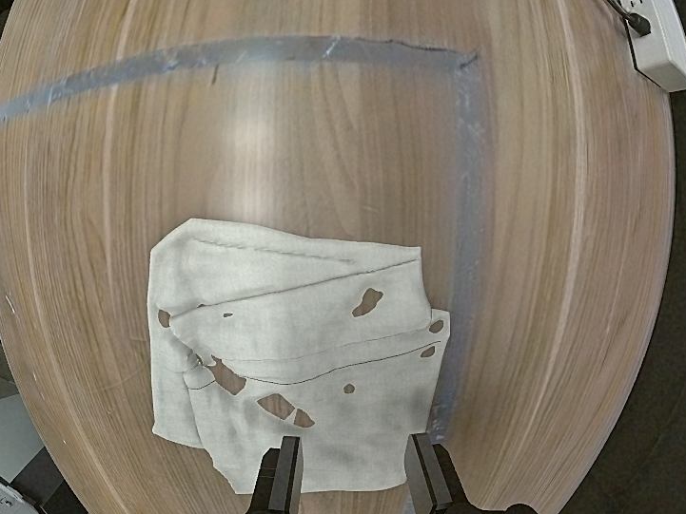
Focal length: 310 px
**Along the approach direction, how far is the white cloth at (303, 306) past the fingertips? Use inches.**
Around 3.5 inches.

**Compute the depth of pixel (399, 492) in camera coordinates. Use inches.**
Around 9.0 inches.

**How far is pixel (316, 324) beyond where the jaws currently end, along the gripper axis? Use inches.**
Around 3.5 inches.

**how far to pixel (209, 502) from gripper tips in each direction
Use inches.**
Left 5.4 inches, down 7.8 inches and forward 3.3 inches.

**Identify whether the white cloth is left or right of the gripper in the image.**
Left.

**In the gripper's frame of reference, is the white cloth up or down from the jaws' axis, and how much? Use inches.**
Up 1.2 inches.

